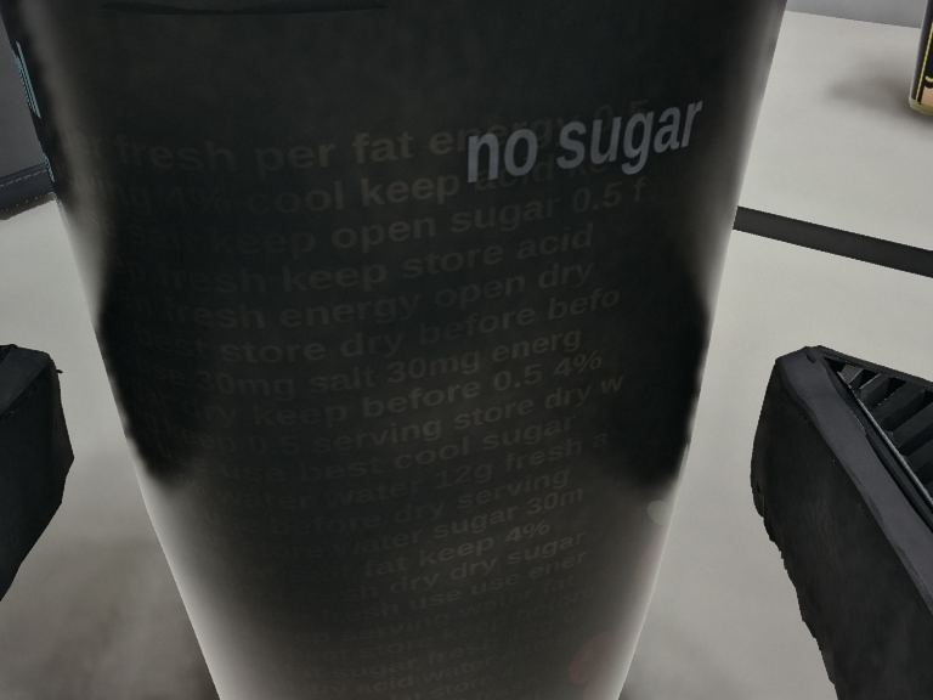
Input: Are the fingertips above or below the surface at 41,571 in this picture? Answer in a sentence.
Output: In the picture, the fingertips are above the surface at 41,571.
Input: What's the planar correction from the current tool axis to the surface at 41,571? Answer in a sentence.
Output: That's 0.073 meters to the left and 0.046 meters down.
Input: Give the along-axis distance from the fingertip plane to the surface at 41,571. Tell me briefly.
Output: 0.020 meters or so.
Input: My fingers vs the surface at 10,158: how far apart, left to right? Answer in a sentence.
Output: My estimate is 0.142 meters to the left.
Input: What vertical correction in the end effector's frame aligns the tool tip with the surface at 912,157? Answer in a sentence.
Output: The up/down move of the end effector in its own frame that lines it up with the surface at 912,157 is 0.022 meters down.
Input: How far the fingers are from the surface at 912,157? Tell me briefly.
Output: Roughly 0.293 meters.
